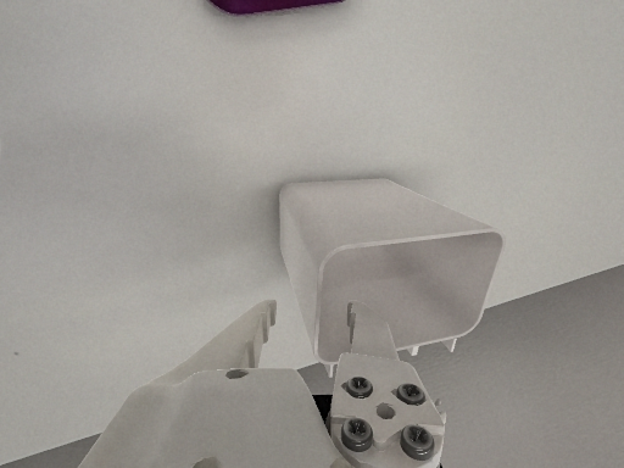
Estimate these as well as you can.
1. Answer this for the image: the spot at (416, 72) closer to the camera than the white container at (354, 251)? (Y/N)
Y
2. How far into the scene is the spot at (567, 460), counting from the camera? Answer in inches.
10.4 in
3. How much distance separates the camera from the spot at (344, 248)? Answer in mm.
126 mm
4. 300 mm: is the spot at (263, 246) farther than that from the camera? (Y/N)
N
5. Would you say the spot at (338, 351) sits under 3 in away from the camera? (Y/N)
N
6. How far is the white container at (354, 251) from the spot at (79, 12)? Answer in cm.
20.4 cm
